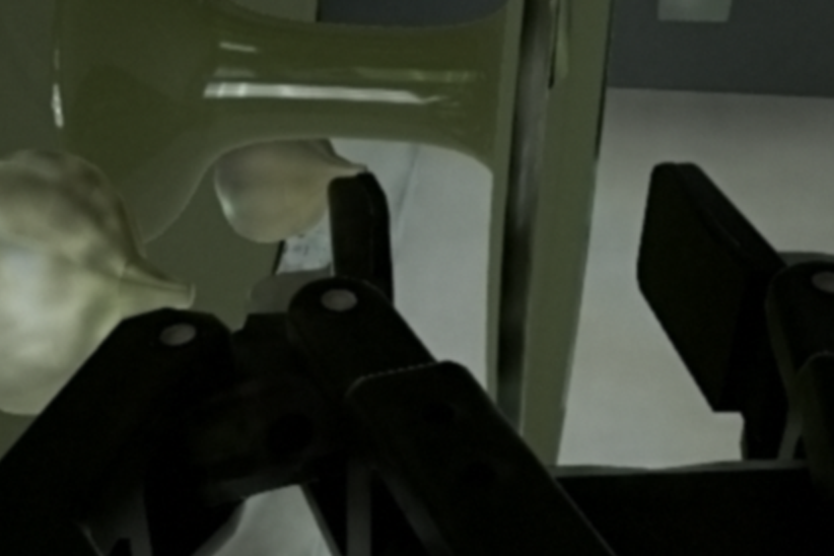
The lateral move that lines the hand up with the green glass cake stand located at column 192, row 85 is 2.2 inches to the left.
The lateral move that lines the hand up with point column 592, row 318 is 5.4 inches to the right.
The lateral move that lines the hand up with point column 622, row 377 is 5.7 inches to the right.
The lateral move that lines the hand up with point column 320, row 215 is 0.9 inches to the left.
In the gripper frame, the vertical correction needed to align with point column 622, row 377 is 9.6 inches down.
